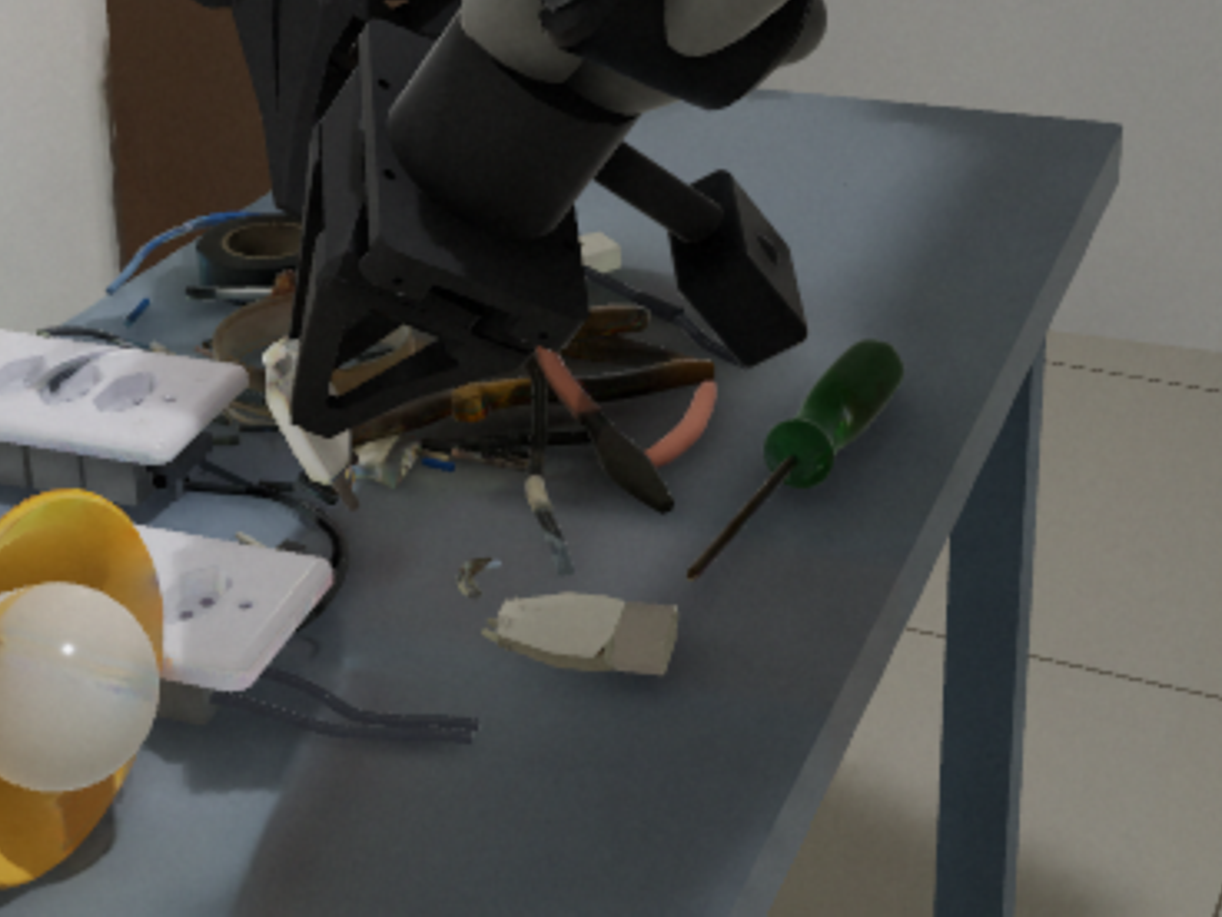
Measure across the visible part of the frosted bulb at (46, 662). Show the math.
True size ≈ 5.9 cm
Endpoints: (46, 582), (46, 789)
Size in the image = 789 − 582 = 207 px
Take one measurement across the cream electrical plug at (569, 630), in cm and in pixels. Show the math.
True size ≈ 6.1 cm
Endpoints: (498, 623), (675, 641)
Size in the image = √((675 − 498)² + (641 − 623)²) = 178 px
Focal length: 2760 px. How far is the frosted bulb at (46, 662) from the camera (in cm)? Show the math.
Depth = focal length × true size / size in the image = 2760 × 5.9 / 207 = 78.7 cm
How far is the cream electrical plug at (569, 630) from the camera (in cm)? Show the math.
Depth = focal length × true size / size in the image = 2760 × 6.1 / 178 = 94.6 cm
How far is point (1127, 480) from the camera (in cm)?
252.6
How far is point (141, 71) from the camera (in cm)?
192.7
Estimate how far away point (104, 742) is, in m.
0.786
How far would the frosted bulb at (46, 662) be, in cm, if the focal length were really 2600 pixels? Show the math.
Depth = focal length × true size / size in the image = 2600 × 5.9 / 207 = 74.1 cm
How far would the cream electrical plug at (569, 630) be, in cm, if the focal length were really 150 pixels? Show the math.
Depth = focal length × true size / size in the image = 150 × 6.1 / 178 = 5.1 cm
